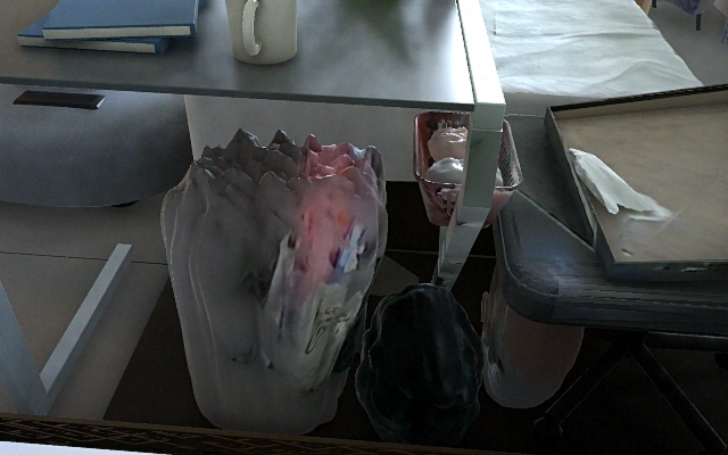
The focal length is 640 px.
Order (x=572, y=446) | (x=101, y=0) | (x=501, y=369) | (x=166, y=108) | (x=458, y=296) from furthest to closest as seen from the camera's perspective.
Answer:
(x=166, y=108), (x=458, y=296), (x=572, y=446), (x=501, y=369), (x=101, y=0)

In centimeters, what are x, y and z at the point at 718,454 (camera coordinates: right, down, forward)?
(54.3, 34.8, 97.7)

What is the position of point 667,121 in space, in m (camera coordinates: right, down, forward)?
(0.488, -0.171, 1.026)

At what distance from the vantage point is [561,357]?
86.0 centimetres

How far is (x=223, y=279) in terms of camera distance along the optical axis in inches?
30.51

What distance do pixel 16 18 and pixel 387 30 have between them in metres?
0.443

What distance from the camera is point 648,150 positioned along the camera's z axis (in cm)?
96.7

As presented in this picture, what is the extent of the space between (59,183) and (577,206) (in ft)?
3.422

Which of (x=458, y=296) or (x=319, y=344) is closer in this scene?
(x=319, y=344)

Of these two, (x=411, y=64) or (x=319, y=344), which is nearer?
(x=411, y=64)

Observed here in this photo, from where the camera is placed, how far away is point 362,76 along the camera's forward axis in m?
0.659

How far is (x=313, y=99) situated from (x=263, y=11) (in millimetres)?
106

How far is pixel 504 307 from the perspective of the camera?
3.074 feet

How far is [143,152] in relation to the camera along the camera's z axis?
4.446ft

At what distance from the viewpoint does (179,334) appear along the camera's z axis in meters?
1.179

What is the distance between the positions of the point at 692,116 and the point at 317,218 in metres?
0.660

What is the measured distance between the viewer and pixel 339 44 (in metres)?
0.728
